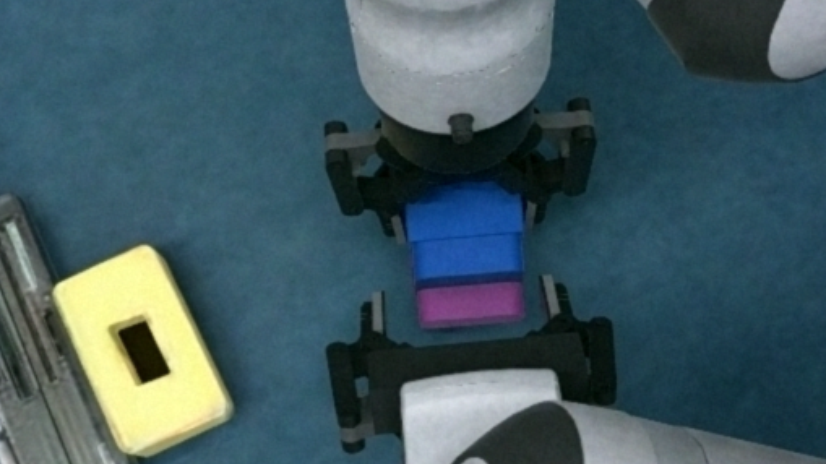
* **the yellow block at (106, 312) max extent:** 0.115 m
* **width across the yellow block at (106, 312):** 0.067 m
* **the pink toy block at (487, 310) observed depth:** 0.666 m
